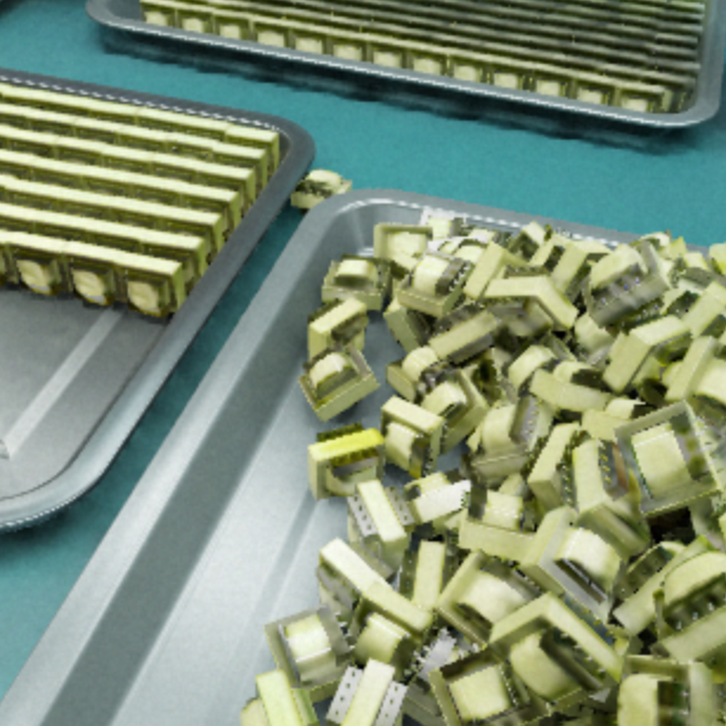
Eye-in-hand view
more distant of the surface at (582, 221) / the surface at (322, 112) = The surface at (322, 112)
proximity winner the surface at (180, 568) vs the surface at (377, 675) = The surface at (377, 675)
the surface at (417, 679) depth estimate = 23 centimetres
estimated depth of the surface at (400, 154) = 49 centimetres
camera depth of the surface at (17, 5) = 63 centimetres
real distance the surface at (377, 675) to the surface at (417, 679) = 1 centimetre
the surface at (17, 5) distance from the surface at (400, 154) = 32 centimetres
